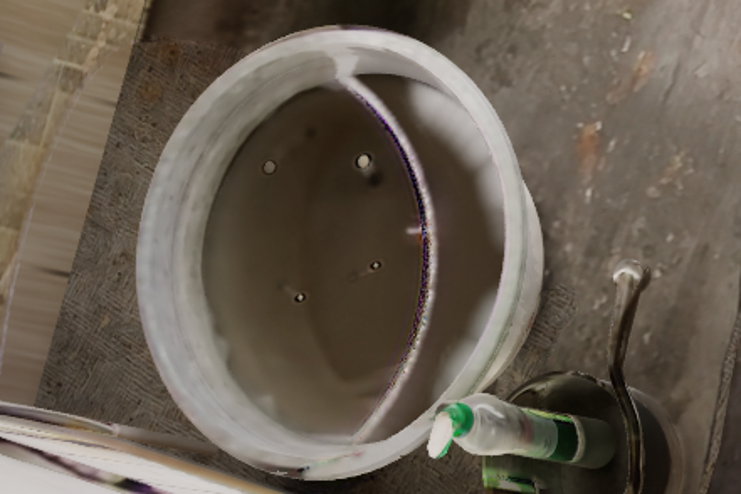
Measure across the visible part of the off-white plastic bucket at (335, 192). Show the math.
Actual size ≈ 45.7 cm
Edge pixels: (169, 394), (493, 107)
Size in the image = √((493 − 169)² + (394 − 107)²) = 433 px
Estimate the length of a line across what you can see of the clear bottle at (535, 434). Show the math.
Actual size ≈ 4.7 cm
Edge pixels: (533, 458), (539, 410)
Size in the image = √((539 − 533)² + (458 − 410)²) = 48 px
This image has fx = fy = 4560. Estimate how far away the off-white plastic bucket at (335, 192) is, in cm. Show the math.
Depth = focal length × actual size / size in the image = 4560 × 45.7 / 433 = 481.3 cm
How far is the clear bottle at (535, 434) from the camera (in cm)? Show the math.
Depth = focal length × actual size / size in the image = 4560 × 4.7 / 48 = 446.5 cm
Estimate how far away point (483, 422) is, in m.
4.340
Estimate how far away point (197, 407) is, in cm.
459.2
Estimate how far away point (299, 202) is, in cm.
466.7
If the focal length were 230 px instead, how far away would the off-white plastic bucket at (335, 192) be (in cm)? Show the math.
Depth = focal length × actual size / size in the image = 230 × 45.7 / 433 = 24.3 cm
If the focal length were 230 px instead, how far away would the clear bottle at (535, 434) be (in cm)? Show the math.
Depth = focal length × actual size / size in the image = 230 × 4.7 / 48 = 22.5 cm
